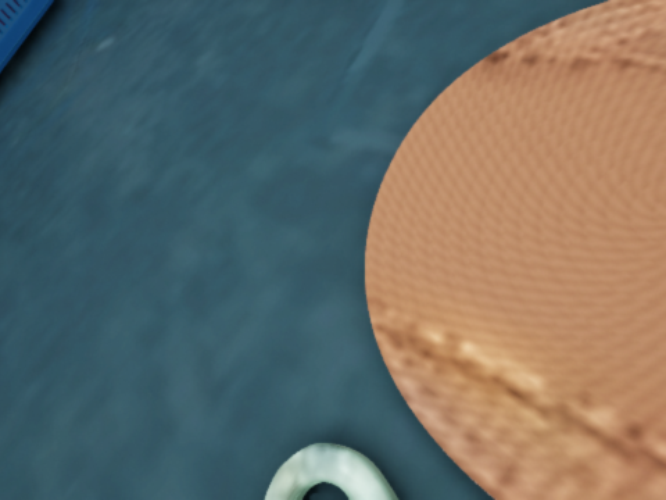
> Range to point [439, 347]?
Options: 15 centimetres | 10 centimetres
10 centimetres
> From this vantage point, how far off is the blue basket at [13, 25]?
Options: 22 centimetres | 14 centimetres | 35 centimetres | 9 centimetres
35 centimetres
> Which is closest to the camera between point [100, 329] and point [336, 311]?
Options: point [336, 311] | point [100, 329]
point [336, 311]
> How far off is point [371, 142] from whoever took this picture?
Options: 14 centimetres | 24 centimetres | 8 centimetres | 42 centimetres
14 centimetres
> distance from camera to point [462, 90]?
Options: 22 centimetres | 8 centimetres | 13 centimetres | 37 centimetres
13 centimetres
> Find the distance between point [229, 349] and the camera.
Options: 7 centimetres | 13 centimetres | 24 centimetres
13 centimetres
> what is distance of point [436, 161] to the camera
Options: 24 centimetres | 17 centimetres | 12 centimetres | 34 centimetres
12 centimetres
> Between the blue basket at [13, 25] and point [336, 311], what's the distance?
Options: 22 centimetres | 137 centimetres | 75 centimetres | 41 centimetres
41 centimetres
